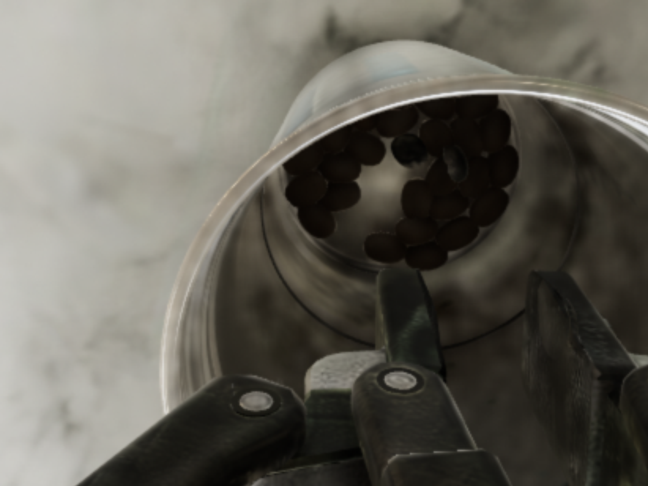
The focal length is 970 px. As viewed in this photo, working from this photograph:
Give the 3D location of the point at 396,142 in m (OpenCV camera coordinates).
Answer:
(0.018, -0.026, 0.250)

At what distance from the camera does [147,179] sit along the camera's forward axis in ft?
0.852

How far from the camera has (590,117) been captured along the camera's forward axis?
0.155m

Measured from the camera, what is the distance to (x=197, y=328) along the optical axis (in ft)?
0.505

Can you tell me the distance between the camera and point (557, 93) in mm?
129

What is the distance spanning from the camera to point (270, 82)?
0.251 metres

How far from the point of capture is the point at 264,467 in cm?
11.4

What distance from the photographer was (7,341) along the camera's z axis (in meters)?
0.276

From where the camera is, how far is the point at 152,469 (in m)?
0.106

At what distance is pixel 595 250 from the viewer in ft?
0.719
